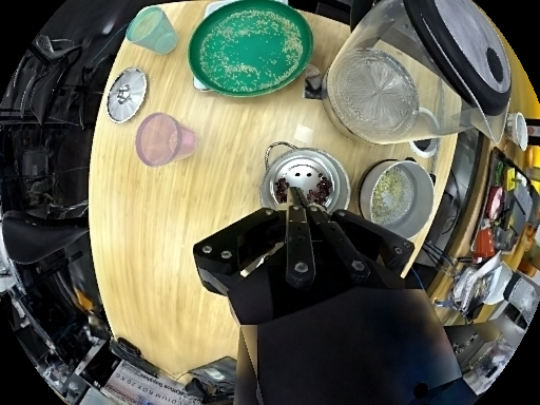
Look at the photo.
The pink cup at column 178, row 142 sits 22.4 cm from the camera.
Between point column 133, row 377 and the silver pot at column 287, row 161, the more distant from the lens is point column 133, row 377.
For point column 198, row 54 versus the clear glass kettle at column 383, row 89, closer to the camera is the clear glass kettle at column 383, row 89.
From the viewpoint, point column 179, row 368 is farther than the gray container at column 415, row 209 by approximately 19.4 cm.
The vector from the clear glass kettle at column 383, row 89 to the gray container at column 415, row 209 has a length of 25.0 cm.
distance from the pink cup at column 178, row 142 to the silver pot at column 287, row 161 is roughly 15.8 cm
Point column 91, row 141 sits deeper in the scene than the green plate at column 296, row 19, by 89.1 cm.
